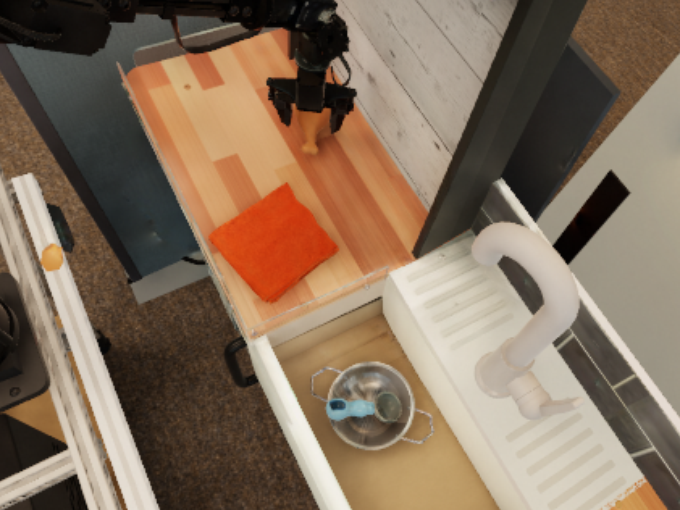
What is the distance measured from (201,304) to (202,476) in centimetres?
32.6

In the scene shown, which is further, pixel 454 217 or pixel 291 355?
pixel 291 355

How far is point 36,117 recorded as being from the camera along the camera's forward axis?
2.556 ft

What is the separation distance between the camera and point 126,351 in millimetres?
1146

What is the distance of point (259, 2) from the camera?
49.1 cm

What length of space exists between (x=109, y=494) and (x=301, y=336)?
0.799ft

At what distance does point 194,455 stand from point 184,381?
0.448 ft

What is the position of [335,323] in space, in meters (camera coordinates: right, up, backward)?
(-0.004, -0.082, -0.700)

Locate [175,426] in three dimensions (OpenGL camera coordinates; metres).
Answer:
(-0.289, -0.308, -1.084)

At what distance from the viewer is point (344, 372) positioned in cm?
67.0

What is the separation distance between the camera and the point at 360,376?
2.257 feet

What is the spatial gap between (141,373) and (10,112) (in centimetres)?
70.3

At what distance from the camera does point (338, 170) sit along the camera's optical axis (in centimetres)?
71.3

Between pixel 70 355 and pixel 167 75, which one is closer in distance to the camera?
pixel 167 75

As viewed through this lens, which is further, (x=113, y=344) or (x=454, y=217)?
(x=113, y=344)

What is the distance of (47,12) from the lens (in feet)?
1.11

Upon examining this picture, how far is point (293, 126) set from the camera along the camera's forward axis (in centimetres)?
74.0

